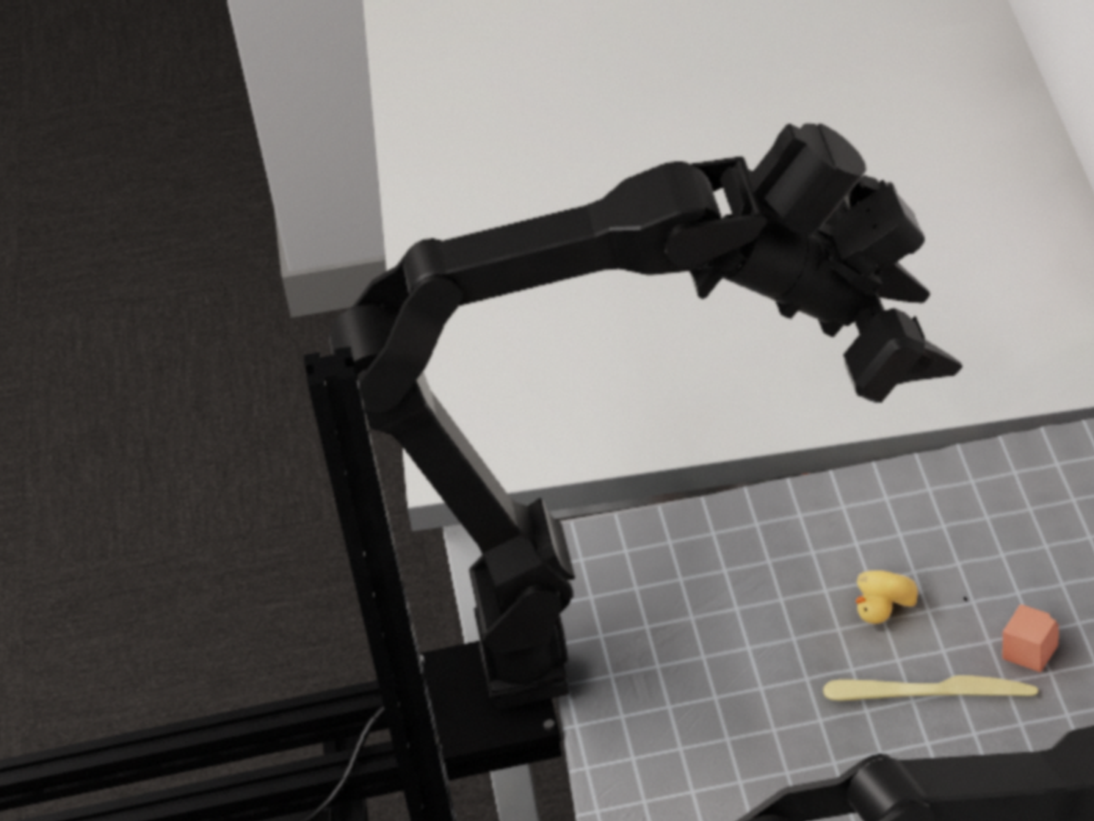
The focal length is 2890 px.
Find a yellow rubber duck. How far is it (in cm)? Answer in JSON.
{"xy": [869, 605], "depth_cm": 240.9}
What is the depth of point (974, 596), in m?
2.440
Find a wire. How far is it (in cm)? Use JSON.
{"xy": [369, 724], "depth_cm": 236.8}
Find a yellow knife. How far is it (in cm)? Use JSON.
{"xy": [844, 687], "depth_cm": 237.2}
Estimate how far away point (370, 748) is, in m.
2.385
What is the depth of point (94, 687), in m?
3.480
